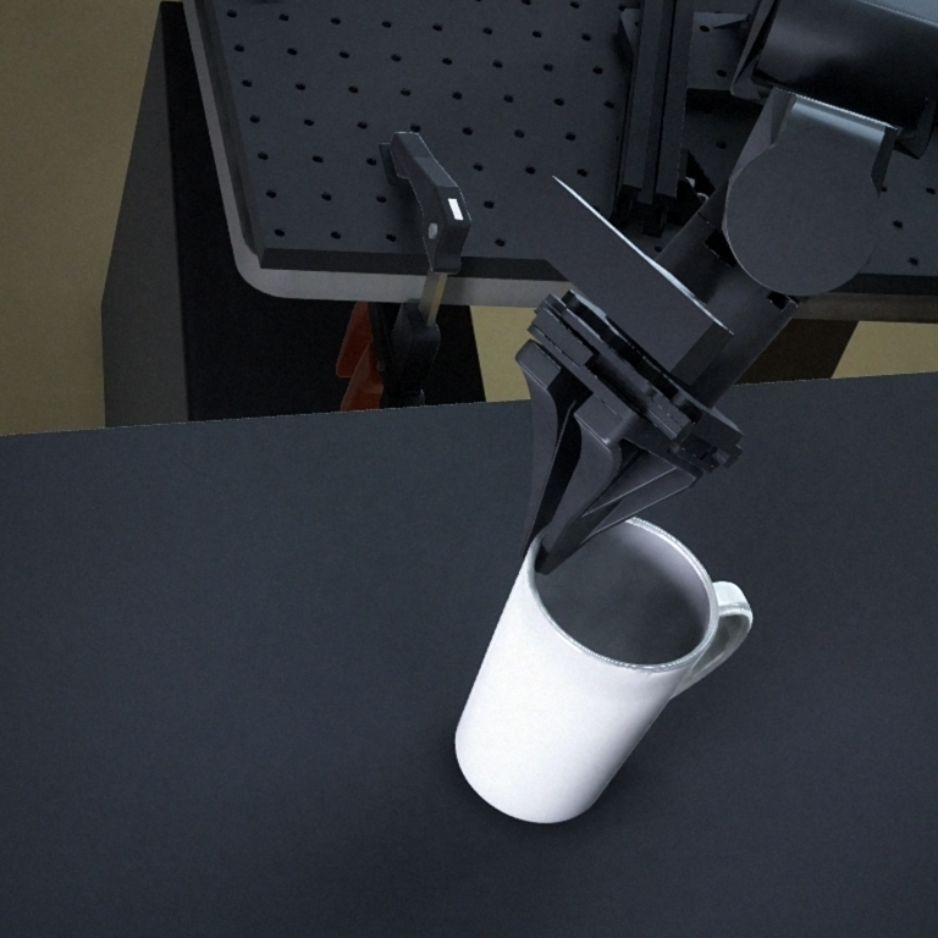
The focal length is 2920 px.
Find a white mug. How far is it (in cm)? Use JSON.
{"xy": [601, 688], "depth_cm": 119.3}
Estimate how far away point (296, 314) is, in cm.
201.5
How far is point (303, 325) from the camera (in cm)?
200.9
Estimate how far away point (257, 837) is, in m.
1.242
